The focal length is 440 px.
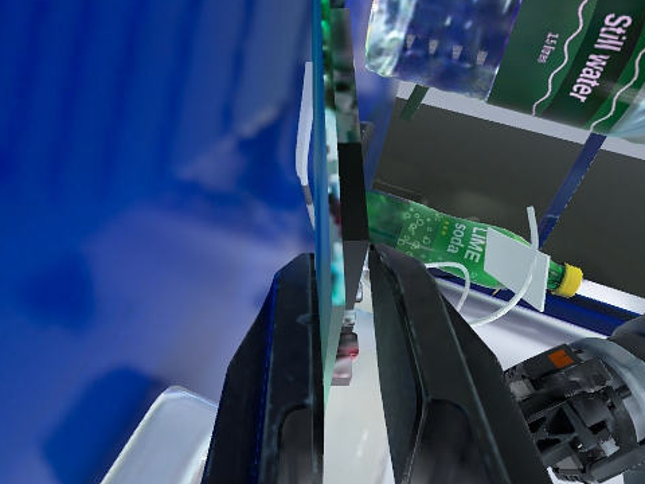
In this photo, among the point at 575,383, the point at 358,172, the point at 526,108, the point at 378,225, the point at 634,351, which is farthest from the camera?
the point at 378,225

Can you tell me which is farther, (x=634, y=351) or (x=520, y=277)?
(x=634, y=351)

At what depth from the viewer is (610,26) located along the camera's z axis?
246 mm

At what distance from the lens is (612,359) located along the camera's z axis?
0.228m

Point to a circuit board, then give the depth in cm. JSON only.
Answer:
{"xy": [341, 291], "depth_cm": 5.3}

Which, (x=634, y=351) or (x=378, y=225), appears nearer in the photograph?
(x=634, y=351)

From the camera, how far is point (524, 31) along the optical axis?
0.846 feet

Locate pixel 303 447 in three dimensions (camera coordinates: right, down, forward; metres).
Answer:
(-0.003, 0.029, 0.061)

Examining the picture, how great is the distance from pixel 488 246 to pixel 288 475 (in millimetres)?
58

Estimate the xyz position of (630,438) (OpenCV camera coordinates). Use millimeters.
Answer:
(146, 94, 216)

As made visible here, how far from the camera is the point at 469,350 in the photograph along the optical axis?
7.2 centimetres

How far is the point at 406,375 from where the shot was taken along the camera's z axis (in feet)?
0.213

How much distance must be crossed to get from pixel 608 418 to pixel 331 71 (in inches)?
8.82

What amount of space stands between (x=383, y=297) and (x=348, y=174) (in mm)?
26

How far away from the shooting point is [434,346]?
0.210 feet

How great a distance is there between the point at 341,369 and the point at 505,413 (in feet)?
0.256

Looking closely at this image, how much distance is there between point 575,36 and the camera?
251mm

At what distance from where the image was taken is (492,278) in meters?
0.452
